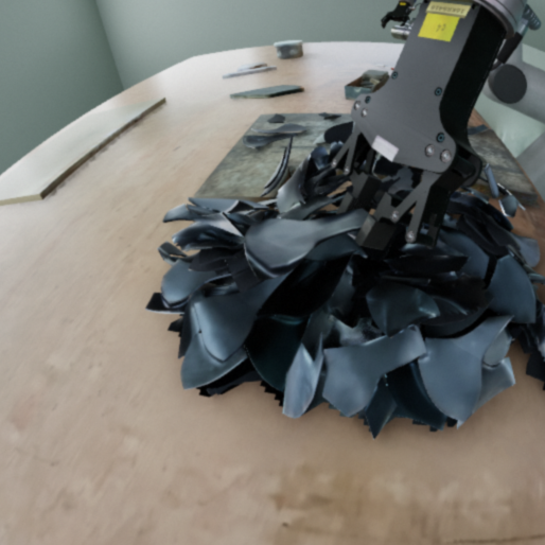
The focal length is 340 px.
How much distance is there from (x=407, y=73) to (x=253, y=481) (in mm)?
244

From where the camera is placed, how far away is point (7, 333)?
28.2cm

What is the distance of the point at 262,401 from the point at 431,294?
0.131 m

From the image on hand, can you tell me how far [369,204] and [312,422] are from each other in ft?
0.461

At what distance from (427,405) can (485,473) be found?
62mm

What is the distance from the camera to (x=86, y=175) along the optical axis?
0.548 meters

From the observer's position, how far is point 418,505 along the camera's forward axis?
0.151m

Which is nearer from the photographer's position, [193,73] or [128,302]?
[128,302]

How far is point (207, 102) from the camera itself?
0.769m

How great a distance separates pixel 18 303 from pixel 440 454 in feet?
1.405

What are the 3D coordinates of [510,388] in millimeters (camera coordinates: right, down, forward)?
(170, 78, 191)

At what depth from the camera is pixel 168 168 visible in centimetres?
49.8

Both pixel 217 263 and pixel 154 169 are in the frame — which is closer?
pixel 217 263

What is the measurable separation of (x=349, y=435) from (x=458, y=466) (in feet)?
0.242

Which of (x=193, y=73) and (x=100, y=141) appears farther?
(x=193, y=73)

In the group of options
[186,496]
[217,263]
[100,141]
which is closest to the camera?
[186,496]

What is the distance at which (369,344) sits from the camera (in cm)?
20.2

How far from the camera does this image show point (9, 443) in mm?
192

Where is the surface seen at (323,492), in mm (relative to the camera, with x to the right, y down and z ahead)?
(32, 125, 165)

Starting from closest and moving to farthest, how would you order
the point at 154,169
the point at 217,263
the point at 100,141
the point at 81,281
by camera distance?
the point at 217,263, the point at 81,281, the point at 154,169, the point at 100,141

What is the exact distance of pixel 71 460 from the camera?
0.185 m

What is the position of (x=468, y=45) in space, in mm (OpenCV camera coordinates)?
(94, -107, 118)

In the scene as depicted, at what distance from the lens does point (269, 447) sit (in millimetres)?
189
